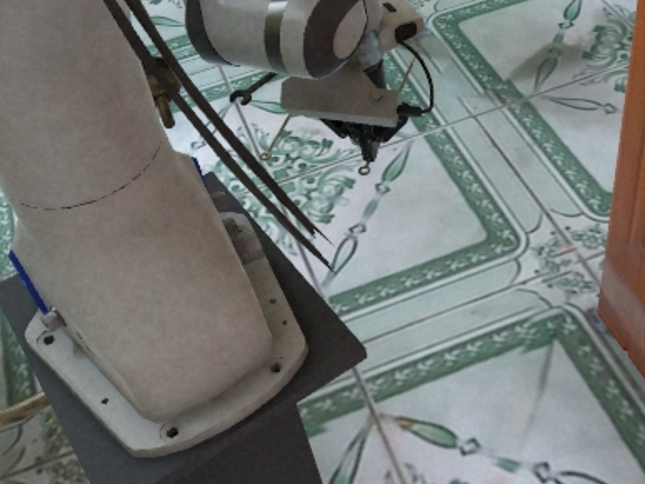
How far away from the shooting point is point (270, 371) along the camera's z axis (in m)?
0.61

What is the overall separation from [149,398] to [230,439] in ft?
0.20

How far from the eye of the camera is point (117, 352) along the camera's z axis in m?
0.56

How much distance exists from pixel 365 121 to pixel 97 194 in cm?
48.2

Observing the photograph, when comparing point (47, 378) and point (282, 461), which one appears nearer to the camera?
point (47, 378)

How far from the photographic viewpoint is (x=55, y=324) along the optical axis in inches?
24.56

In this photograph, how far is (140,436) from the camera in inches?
23.15

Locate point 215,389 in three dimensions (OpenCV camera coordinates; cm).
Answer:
(-7.1, 9.8, 59.4)

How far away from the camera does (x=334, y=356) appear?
0.62m

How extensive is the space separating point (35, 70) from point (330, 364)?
273 mm

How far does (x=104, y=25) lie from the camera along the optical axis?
469 millimetres

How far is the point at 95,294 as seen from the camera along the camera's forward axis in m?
0.57

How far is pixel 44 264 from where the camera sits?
58.7cm

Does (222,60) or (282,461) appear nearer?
(282,461)

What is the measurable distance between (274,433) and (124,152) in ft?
0.97

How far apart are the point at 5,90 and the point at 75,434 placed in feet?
0.81

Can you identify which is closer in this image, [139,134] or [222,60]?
[139,134]

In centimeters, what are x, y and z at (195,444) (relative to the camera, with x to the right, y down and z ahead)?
(-8.3, 13.3, 58.8)

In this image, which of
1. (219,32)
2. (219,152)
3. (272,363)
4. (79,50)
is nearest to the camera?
(219,152)

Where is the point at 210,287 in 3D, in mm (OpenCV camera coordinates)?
(-72, 30, 577)

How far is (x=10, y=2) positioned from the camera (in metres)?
0.43

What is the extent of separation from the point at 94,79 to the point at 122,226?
106mm

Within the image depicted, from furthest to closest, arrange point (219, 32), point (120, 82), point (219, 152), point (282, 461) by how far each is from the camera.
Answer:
point (219, 32), point (282, 461), point (120, 82), point (219, 152)
